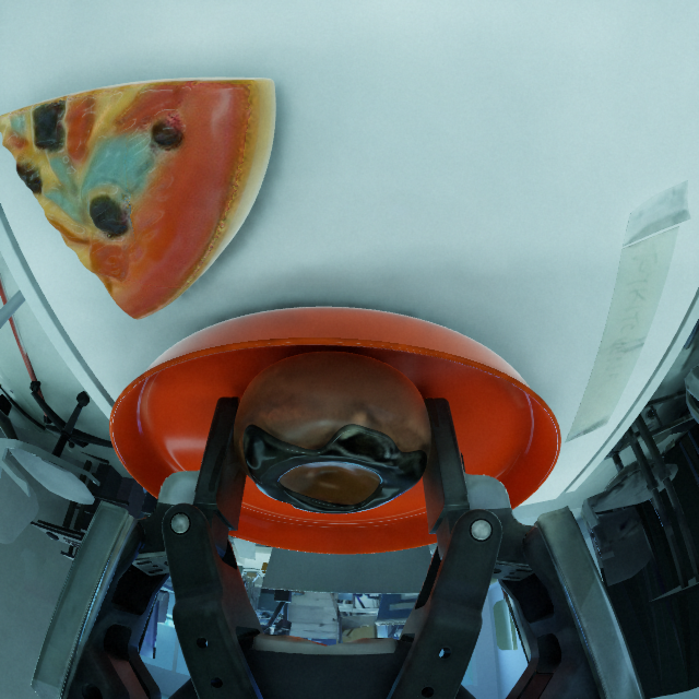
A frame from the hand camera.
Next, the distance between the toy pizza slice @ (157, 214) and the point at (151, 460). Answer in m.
That's roughly 0.128 m.
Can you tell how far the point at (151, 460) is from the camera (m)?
Somewhere near 0.142 m.
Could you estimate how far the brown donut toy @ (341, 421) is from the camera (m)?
Roughly 0.080 m.
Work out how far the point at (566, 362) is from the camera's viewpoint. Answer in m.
Its depth is about 0.108 m.
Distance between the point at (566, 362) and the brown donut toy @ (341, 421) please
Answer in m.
Best guess: 0.085 m.
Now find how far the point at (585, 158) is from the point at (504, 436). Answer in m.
0.110 m
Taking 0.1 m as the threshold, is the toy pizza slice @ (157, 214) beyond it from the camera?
Nope
